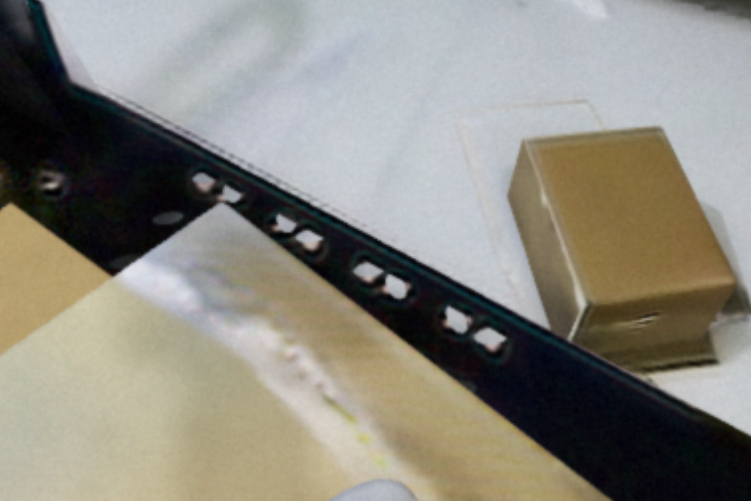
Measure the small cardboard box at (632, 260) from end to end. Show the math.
True span ≈ 16.3 cm
Endpoints: (590, 131), (660, 343)
Span in the image = √((660 - 590)² + (343 - 131)²) = 223 px
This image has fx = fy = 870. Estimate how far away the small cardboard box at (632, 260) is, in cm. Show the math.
Depth = focal length × true span / span in the image = 870 × 16.3 / 223 = 63.6 cm
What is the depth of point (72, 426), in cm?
13.7
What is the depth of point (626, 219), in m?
0.61
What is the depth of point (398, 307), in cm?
51.4
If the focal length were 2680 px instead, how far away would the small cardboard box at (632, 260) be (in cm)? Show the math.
Depth = focal length × true span / span in the image = 2680 × 16.3 / 223 = 195.9 cm
